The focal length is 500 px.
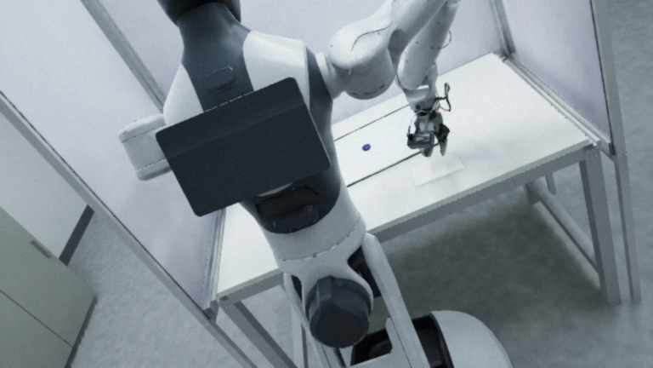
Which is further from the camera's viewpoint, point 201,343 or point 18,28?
point 201,343

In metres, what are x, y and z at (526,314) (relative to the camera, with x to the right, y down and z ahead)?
(0.727, 0.474, 1.812)

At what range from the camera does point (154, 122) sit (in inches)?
40.64

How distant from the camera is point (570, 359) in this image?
163.2 centimetres

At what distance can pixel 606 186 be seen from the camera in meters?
2.084

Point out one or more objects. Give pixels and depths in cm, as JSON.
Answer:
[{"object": "white postcard", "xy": [447, 161], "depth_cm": 145.2}]

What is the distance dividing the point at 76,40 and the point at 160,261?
2.197 feet

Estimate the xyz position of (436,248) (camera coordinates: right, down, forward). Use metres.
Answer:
(0.492, 0.287, 2.229)

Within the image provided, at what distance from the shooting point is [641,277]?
173.5cm

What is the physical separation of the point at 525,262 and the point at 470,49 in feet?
2.813

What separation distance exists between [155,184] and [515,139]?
1067 millimetres

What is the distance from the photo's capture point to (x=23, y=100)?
43.55 inches

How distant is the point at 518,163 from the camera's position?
132.6cm

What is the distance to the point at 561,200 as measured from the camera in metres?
2.131

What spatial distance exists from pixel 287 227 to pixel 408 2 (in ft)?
1.668

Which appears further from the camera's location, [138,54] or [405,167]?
[138,54]

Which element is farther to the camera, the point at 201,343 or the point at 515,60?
the point at 201,343

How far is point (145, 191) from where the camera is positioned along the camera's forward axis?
145.1cm
